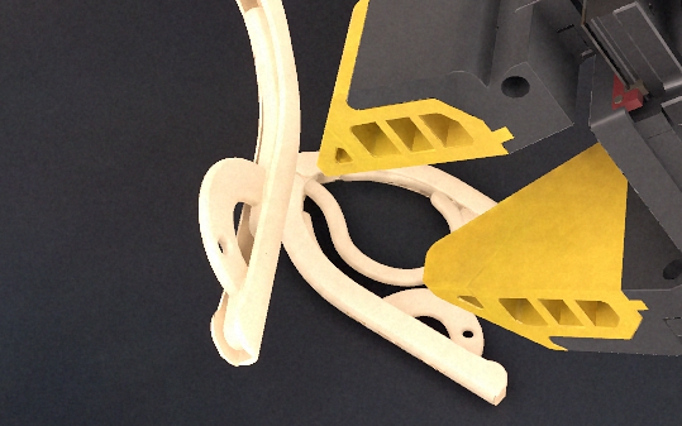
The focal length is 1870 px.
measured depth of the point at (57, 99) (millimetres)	784
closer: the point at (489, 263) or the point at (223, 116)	point at (489, 263)
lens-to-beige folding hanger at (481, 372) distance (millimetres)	690
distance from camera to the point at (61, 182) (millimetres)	757
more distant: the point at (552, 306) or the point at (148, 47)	point at (148, 47)
